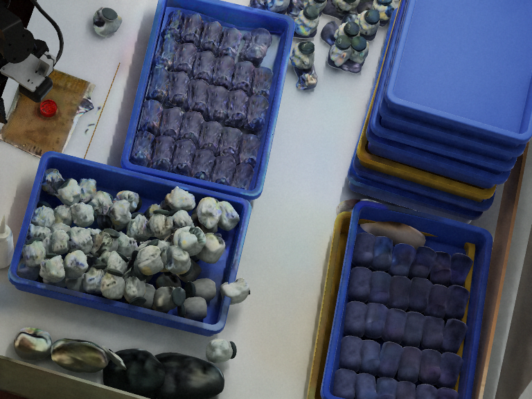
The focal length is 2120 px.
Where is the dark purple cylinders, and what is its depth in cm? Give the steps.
Position in the image: (392, 356)
Opposite edges: (345, 314), (467, 330)
Size in the image = sqrt((467 - 345)^2 + (330 - 314)^2) = 123 px
Real size: about 20.8 cm
Distance = focal length * real size / size in the image = 2120 * 20.8 / 123 = 358.5 cm
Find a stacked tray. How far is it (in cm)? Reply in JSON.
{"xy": [480, 206], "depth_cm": 366.9}
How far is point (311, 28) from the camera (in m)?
3.85
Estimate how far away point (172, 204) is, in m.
3.63
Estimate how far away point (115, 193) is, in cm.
369.1
